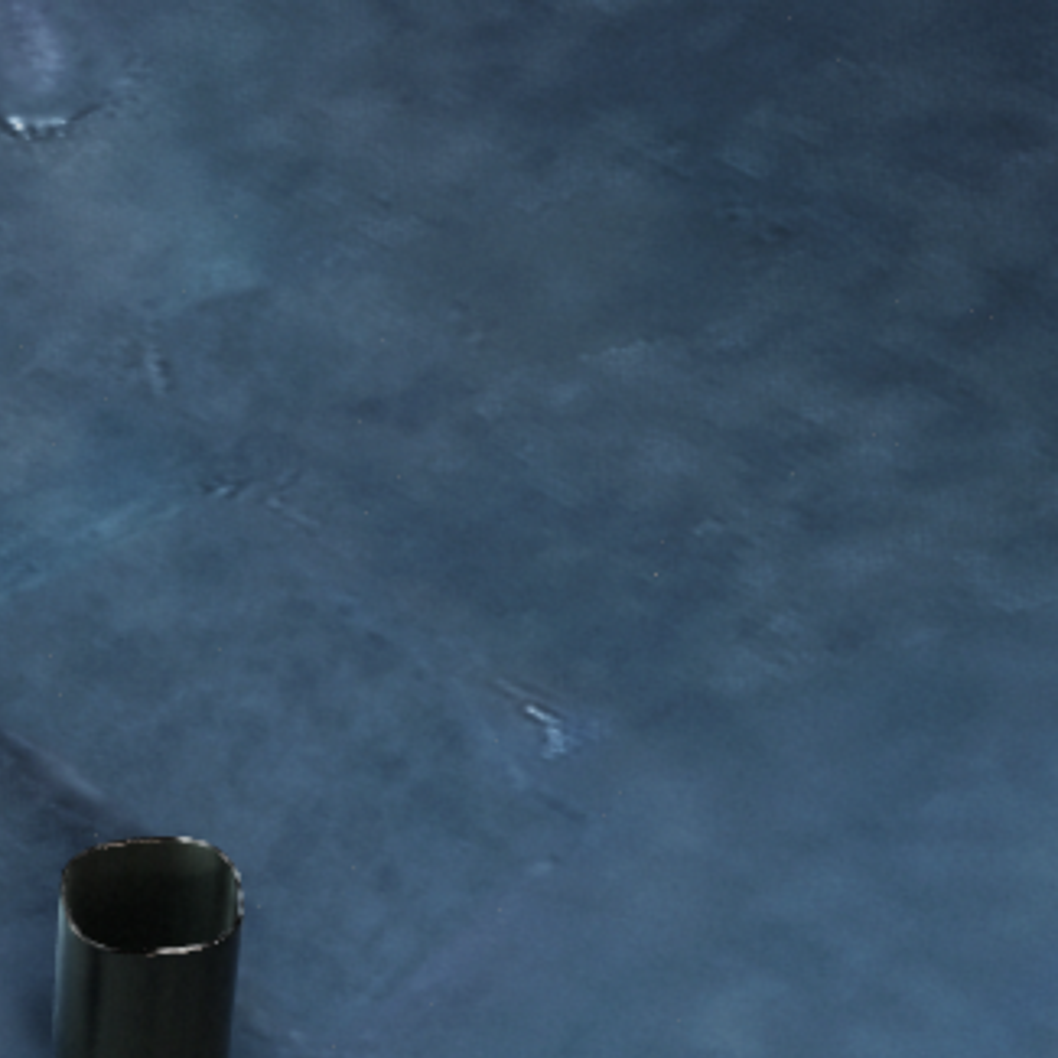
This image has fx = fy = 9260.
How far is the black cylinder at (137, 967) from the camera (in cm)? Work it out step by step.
True size ≈ 3.8 cm
Edge pixels: (56, 963), (237, 973)
Apparent size = √((237 − 56)² + (973 − 963)²) = 181 px
Depth = focal length × true size ÷ apparent size = 9260 × 3.8 ÷ 181 = 194.4 cm
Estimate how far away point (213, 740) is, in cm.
201.0
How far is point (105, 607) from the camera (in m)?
2.04
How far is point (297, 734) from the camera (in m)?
2.01
